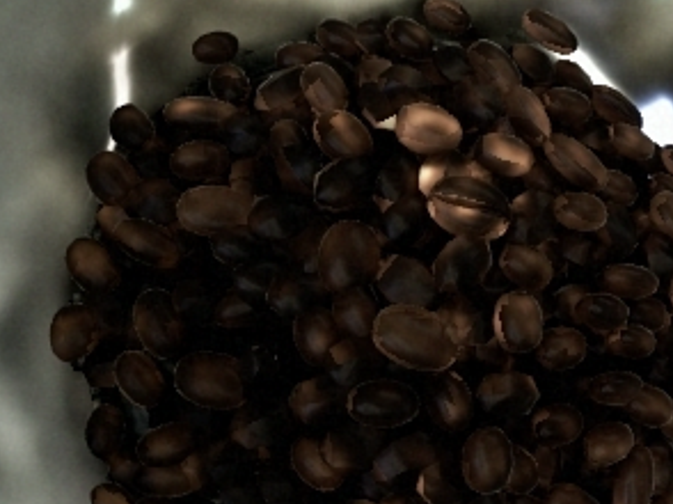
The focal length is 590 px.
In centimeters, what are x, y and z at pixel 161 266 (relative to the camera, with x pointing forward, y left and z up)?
(9.1, 2.8, -0.2)

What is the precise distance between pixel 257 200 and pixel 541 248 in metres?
0.046

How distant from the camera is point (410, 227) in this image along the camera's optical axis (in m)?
0.086

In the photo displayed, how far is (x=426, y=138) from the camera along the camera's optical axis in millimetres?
89

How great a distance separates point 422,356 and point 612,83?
0.227 feet

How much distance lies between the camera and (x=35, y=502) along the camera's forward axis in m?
0.073

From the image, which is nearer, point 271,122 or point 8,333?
point 8,333

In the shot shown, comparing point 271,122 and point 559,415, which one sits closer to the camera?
point 559,415

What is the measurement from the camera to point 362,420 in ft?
0.256

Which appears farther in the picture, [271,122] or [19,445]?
[271,122]

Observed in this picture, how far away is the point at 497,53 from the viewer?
93 millimetres

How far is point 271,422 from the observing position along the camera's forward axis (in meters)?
0.081

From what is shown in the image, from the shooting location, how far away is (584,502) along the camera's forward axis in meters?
0.077

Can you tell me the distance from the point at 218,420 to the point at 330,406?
1.9 cm

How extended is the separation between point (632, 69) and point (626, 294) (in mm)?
48

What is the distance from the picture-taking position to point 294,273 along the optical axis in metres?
0.087

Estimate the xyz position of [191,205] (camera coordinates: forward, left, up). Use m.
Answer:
(0.089, 0.023, 0.007)

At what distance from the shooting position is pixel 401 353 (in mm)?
79

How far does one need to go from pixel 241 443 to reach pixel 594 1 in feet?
0.330

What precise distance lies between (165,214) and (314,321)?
0.030 meters

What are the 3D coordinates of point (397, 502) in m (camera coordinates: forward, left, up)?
(0.076, -0.008, -0.035)
